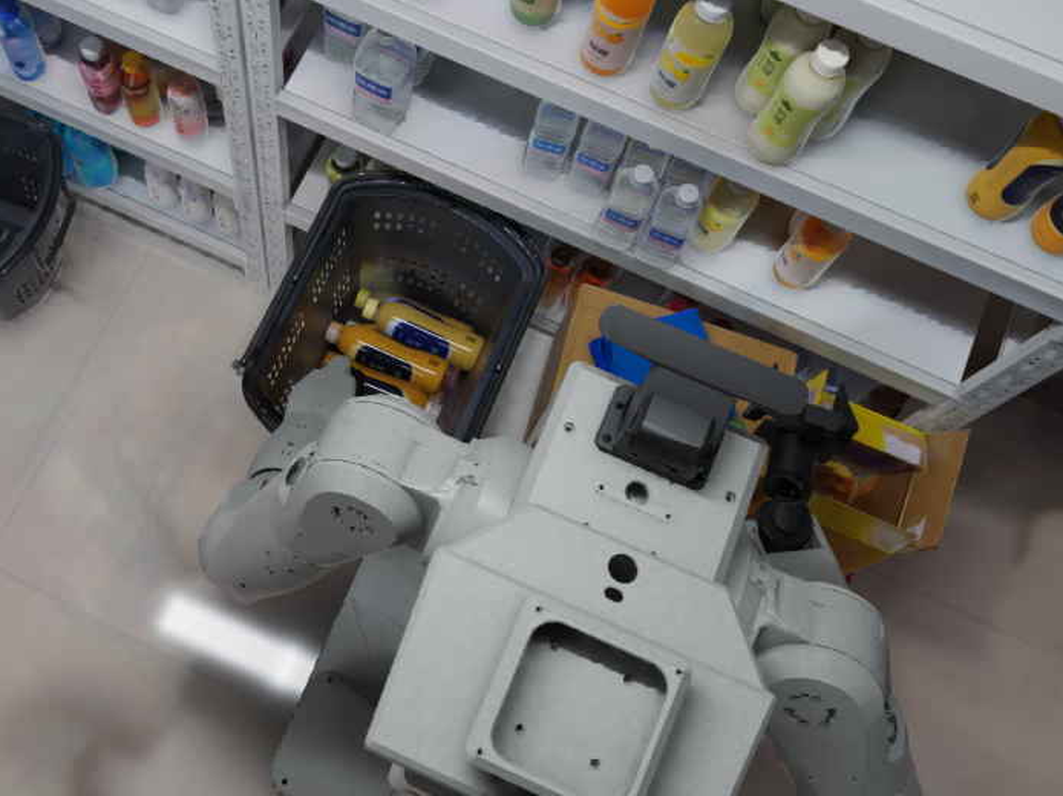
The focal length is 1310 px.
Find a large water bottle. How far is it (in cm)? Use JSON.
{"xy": [372, 84], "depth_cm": 189.0}
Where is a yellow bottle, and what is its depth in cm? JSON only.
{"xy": [391, 317], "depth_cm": 231.6}
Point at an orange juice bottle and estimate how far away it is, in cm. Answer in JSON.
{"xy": [611, 14], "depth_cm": 152.2}
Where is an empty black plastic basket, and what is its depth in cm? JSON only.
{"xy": [14, 265], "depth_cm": 247.8}
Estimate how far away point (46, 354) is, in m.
2.81
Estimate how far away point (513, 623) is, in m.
0.97
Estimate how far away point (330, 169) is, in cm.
228.2
